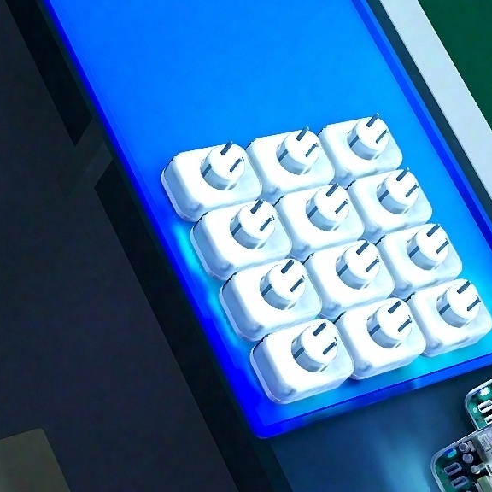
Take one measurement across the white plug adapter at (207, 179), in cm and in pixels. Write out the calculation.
Actual size ≈ 8.4 cm
Edge pixels: (167, 194), (251, 164)
Size in pixels = √((251 - 167)² + (194 - 164)²) = 89 px
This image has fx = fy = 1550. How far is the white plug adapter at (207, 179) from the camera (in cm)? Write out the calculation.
Distance from the camera = focal length · actual size / size in pixels = 1550 · 8.4 / 89 = 146.3 cm
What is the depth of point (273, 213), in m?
1.399
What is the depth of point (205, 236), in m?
1.358
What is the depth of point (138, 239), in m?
2.316
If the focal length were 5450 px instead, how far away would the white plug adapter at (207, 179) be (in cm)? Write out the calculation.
Distance from the camera = focal length · actual size / size in pixels = 5450 · 8.4 / 89 = 514.4 cm
